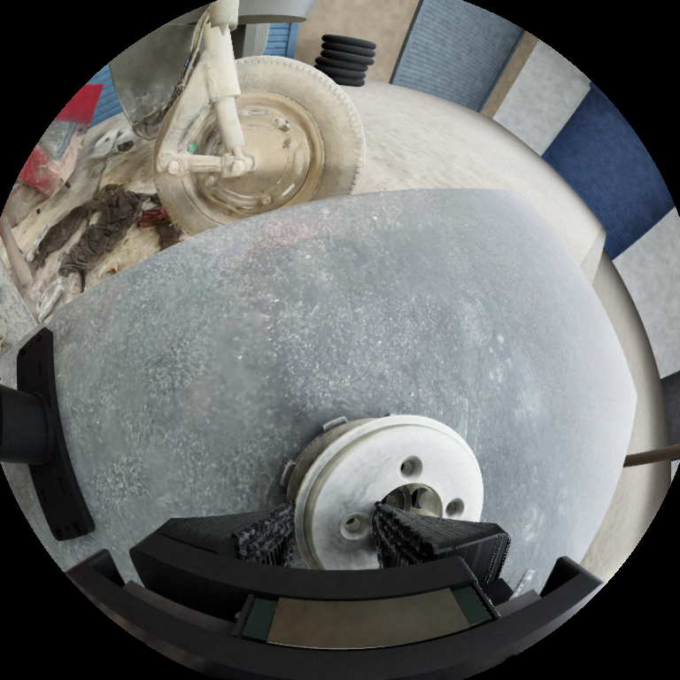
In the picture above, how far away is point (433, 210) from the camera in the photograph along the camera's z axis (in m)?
0.284

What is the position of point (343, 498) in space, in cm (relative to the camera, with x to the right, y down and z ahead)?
(0.2, 7.1, 9.5)

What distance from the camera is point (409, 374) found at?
0.190 metres

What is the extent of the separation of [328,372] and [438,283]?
0.475 ft

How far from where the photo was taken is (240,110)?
0.274 meters

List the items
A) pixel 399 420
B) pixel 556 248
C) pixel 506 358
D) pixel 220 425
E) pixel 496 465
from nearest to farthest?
pixel 399 420 → pixel 220 425 → pixel 496 465 → pixel 506 358 → pixel 556 248

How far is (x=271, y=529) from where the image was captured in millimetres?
64

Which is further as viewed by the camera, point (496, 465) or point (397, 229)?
point (397, 229)

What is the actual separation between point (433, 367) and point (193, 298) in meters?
0.206

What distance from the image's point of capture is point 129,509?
10.6 centimetres

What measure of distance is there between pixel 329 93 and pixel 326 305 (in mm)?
387

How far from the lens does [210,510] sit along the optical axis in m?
0.124

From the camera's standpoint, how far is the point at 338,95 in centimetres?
27.1

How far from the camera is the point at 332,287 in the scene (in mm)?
205

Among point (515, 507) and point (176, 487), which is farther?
point (515, 507)

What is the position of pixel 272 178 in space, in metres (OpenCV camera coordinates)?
(-0.126, -0.300, 0.383)

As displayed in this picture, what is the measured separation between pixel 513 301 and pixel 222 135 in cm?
48.1
